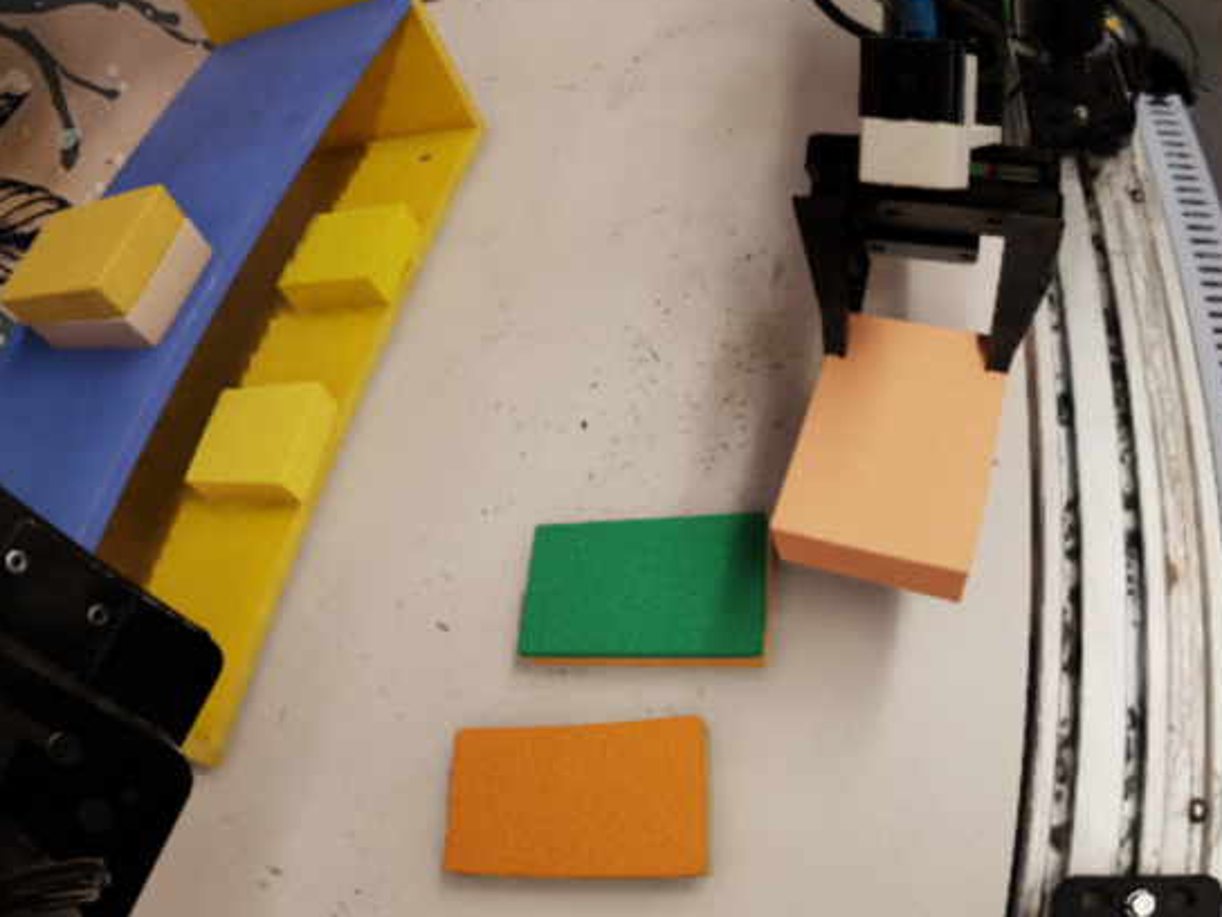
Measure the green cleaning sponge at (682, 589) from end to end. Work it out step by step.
True size ≈ 11.5 cm
Edges: (525, 589), (770, 589)
Size in pixels = 770 − 525 = 245 px
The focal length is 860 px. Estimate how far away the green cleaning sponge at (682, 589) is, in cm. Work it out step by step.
Distance from the camera = focal length × true size ÷ size in pixels = 860 × 11.5 ÷ 245 = 40.4 cm
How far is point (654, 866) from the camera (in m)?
0.313
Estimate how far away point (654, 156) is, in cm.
58.8
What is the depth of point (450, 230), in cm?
61.1
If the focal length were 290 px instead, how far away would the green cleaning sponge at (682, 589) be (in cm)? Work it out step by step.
Distance from the camera = focal length × true size ÷ size in pixels = 290 × 11.5 ÷ 245 = 13.6 cm
